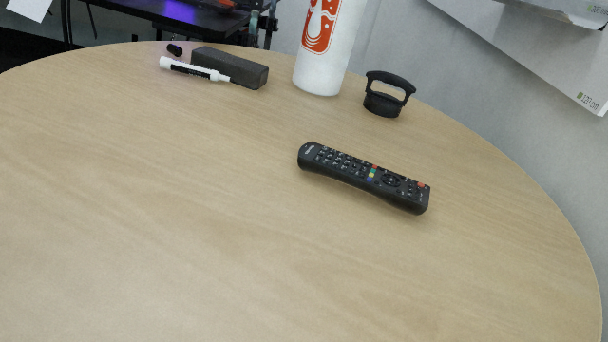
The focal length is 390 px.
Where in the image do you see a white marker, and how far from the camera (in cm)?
(198, 71), 61.5 cm

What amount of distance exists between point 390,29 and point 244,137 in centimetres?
151.0

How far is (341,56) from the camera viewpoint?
654 mm

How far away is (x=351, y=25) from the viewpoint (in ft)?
2.058

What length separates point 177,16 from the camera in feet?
2.539

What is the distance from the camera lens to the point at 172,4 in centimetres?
84.2

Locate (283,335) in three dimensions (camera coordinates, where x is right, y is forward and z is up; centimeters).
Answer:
(-1.5, 27.8, -11.8)

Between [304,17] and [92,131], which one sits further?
[304,17]

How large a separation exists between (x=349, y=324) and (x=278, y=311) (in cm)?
5.6

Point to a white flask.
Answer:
(322,76)

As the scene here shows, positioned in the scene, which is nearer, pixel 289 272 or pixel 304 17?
pixel 289 272

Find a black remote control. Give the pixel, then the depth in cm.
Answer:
(381, 180), 44.2 cm

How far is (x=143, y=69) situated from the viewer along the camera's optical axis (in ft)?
1.968

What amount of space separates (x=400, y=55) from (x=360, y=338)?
4.744 feet

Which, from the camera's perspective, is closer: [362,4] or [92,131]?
[92,131]

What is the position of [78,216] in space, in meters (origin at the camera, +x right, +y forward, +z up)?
(-0.189, 0.325, -0.038)

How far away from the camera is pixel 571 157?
57.2 centimetres

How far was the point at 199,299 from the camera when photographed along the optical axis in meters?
0.286

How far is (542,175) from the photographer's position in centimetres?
62.2

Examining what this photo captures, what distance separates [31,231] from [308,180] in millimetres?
267

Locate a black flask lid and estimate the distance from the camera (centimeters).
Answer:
(388, 109), 66.6 centimeters
